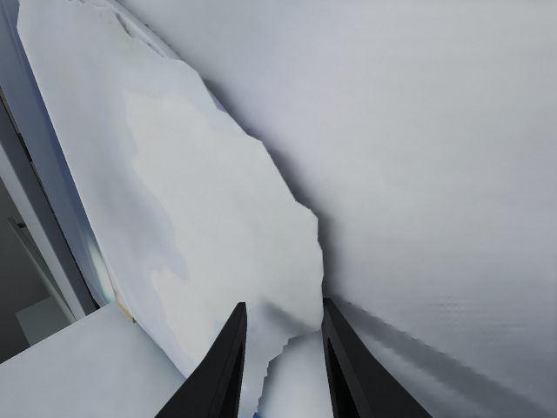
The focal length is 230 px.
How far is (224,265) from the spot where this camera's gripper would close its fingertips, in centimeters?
4.0

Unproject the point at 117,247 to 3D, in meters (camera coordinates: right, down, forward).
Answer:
(-0.166, 0.040, 0.240)

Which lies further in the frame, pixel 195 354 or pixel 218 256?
pixel 195 354

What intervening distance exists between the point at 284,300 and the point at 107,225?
0.217 metres

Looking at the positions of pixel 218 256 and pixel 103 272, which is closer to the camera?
pixel 218 256

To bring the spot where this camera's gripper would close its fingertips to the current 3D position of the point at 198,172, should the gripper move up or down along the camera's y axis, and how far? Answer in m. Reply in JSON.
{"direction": "up", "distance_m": 0.062}

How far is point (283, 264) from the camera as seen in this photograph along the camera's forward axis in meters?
0.098

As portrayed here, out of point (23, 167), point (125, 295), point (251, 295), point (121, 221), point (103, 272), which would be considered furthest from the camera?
point (23, 167)

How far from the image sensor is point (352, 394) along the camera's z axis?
0.213 feet

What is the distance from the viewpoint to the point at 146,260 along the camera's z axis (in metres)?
0.201

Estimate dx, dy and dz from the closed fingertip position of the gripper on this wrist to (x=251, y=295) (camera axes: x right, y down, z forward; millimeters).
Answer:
(-16, 0, 14)

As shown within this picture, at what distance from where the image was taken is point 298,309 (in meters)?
0.104

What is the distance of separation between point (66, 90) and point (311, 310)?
226 millimetres

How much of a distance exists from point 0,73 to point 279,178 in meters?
0.748

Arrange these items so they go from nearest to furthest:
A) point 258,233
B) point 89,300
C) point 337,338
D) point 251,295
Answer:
point 337,338
point 258,233
point 251,295
point 89,300

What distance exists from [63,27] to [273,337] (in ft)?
0.728

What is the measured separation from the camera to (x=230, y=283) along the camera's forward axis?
129mm

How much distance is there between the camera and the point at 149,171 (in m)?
0.140

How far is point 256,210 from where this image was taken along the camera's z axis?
0.096 m

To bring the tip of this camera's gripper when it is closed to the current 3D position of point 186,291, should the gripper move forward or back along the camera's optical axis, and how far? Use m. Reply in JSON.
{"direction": "forward", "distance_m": 0.066}

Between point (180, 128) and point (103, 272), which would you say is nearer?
point (180, 128)

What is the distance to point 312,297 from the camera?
0.323ft

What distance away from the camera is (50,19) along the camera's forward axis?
14.7 centimetres

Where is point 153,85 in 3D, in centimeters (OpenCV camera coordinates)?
(-5.9, -5.8, 10.9)

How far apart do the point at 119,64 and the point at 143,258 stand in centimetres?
15.0

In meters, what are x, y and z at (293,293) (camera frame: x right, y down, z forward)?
(0.007, 0.037, 0.101)

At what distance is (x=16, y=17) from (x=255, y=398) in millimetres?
539
